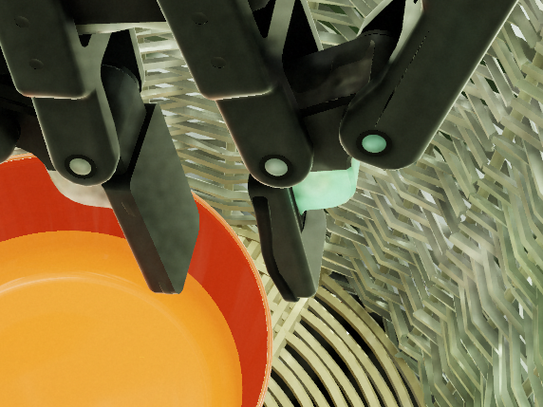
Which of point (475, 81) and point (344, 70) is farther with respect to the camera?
point (475, 81)

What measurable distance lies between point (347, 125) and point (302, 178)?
0.016 m

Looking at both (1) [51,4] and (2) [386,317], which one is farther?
(2) [386,317]

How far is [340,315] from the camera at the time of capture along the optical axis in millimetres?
374

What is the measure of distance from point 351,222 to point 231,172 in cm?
4.0

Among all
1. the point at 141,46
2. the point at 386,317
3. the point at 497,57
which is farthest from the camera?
the point at 386,317

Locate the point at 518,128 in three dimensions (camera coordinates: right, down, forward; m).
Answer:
(0.057, -0.017, 0.279)

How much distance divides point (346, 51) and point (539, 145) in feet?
0.277

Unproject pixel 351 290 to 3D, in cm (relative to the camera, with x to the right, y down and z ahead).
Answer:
(2.5, 2.7, 37.4)

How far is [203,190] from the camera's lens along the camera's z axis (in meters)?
0.373

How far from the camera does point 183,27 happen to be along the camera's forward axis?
0.181 meters

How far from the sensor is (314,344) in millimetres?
362

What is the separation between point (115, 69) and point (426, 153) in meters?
0.115

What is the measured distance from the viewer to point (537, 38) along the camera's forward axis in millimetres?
265

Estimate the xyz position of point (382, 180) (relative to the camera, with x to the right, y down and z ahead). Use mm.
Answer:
(31, -6, 338)

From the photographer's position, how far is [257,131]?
203 mm

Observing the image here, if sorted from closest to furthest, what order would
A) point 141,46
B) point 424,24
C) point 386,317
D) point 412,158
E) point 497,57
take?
point 424,24
point 412,158
point 497,57
point 141,46
point 386,317

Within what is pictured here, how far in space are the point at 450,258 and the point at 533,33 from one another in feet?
0.256

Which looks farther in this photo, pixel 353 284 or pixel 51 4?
pixel 353 284

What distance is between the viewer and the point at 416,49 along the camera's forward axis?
183 millimetres

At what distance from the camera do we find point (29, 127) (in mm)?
220

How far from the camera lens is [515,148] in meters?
0.284

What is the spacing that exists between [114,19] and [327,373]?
0.607 ft
